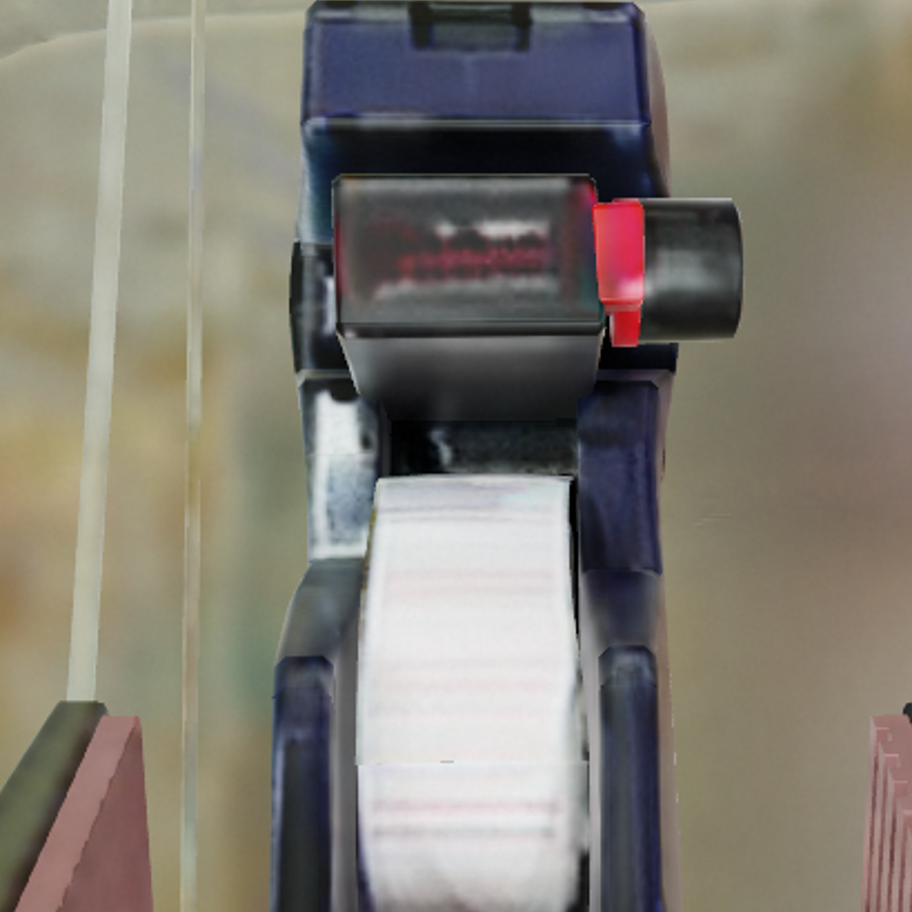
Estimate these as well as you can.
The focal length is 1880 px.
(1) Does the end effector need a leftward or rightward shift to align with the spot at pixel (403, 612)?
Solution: Pretty sure it's left.
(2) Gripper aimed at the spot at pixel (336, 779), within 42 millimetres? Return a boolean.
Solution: True
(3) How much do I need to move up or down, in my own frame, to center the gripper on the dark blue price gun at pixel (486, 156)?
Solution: Offset is 37 millimetres up.
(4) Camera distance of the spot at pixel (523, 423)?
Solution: It's about 248 millimetres away.
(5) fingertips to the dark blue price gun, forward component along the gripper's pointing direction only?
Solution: Roughly 82 millimetres ahead of the tips.
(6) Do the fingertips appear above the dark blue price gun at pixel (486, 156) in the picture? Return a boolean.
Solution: False.
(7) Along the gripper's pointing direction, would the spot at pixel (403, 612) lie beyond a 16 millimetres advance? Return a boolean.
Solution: True
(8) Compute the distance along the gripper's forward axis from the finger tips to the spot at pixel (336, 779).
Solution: Looks like 14 millimetres.
